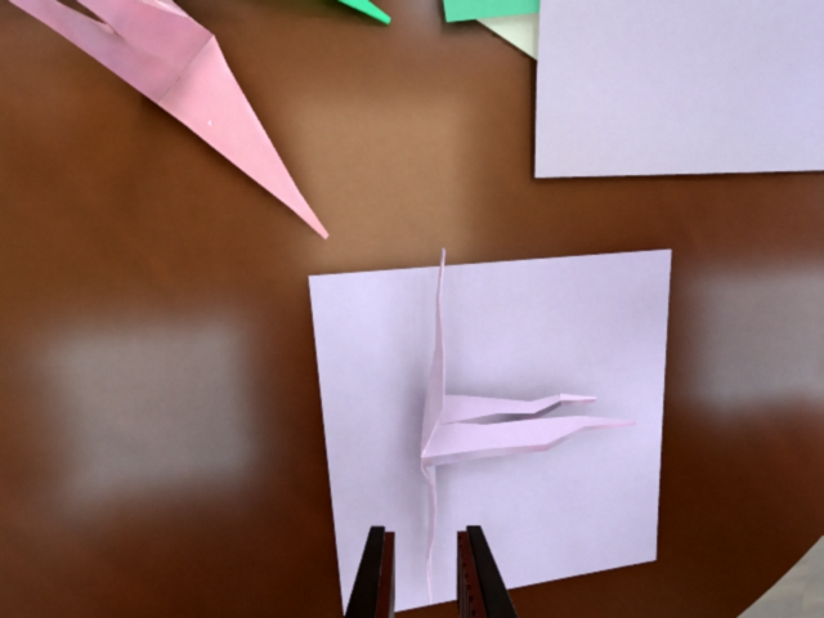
how to center the jaws on the lavender crane located at 455,415? left or right, up or down, how much
A. 0.4 inches right, 1.5 inches up
B. 0.4 inches right, 1.5 inches down
A. 0.4 inches right, 1.5 inches up
The pale green paper square located at 519,31 left of the gripper?
A. Yes
B. No
B. No
quick one: wrist camera frame, up or down for the fingers to point at the point at 422,32
A. down
B. up
B. up
